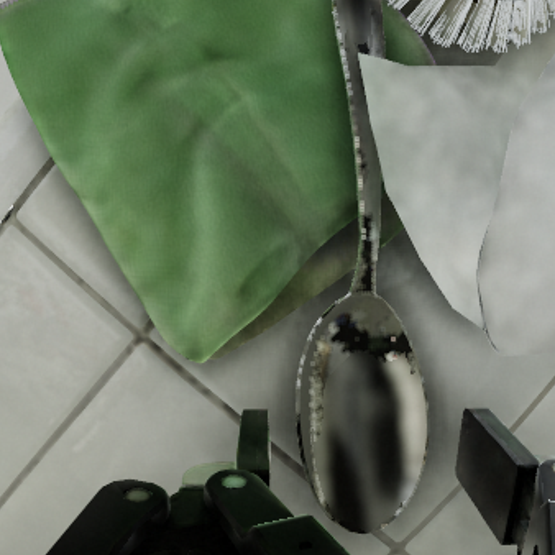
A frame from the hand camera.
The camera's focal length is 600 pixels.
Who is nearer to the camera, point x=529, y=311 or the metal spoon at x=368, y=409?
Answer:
point x=529, y=311
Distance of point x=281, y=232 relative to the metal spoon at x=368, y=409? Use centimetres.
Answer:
5.9 centimetres
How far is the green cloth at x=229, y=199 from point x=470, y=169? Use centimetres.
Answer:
6.9 centimetres
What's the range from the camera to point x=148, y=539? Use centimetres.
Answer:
10.1 centimetres
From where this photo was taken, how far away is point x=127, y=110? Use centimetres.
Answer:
16.7 centimetres
